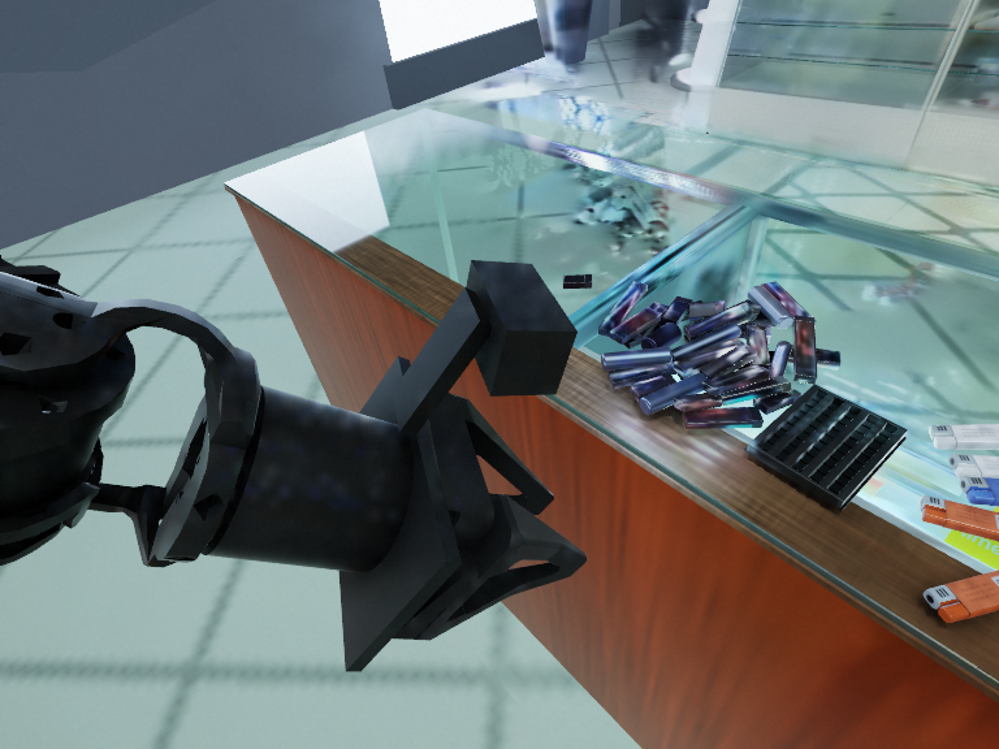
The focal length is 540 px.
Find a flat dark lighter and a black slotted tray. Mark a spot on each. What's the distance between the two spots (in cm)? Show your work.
Flat dark lighter: pixel (726, 366), depth: about 60.2 cm
Black slotted tray: pixel (844, 438), depth: about 53.2 cm
Offset in the image plane: about 11.4 cm
Depth offset = 60.2 - 53.2 = 7.0 cm
Straight-line distance = sqrt(offset in the image plane^2 + depth offset^2) = sqrt(11.4^2 + 7.0^2) = 13.4 cm
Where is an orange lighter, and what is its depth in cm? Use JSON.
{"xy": [960, 522], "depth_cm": 45.5}
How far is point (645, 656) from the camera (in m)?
0.873
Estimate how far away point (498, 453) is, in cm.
24.4
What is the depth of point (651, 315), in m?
0.674
